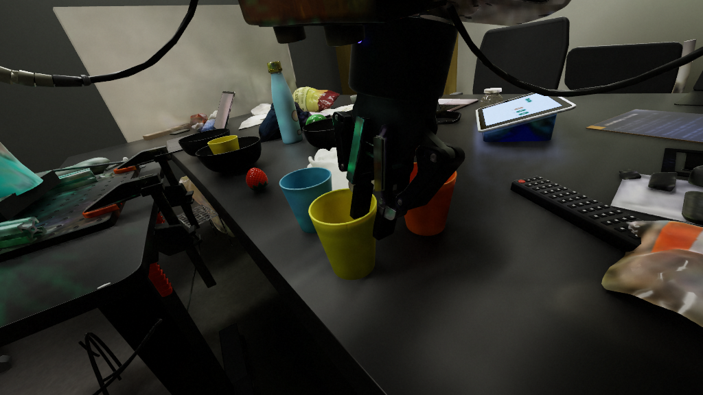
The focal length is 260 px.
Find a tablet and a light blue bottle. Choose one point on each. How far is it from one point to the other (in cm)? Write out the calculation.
Tablet: at (531, 110), depth: about 62.4 cm
Light blue bottle: at (292, 123), depth: about 87.5 cm
Difference across the image: about 63.5 cm
Depth difference = 87.5 - 62.4 = 25.1 cm
Total distance = sqrt(difference across the image^2 + depth difference^2) = sqrt(63.5^2 + 25.1^2) = 68.3 cm
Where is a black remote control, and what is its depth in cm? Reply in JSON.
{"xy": [609, 232], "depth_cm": 30.1}
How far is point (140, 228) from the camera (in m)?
0.353
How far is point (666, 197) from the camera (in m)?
0.361
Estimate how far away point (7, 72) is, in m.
0.181
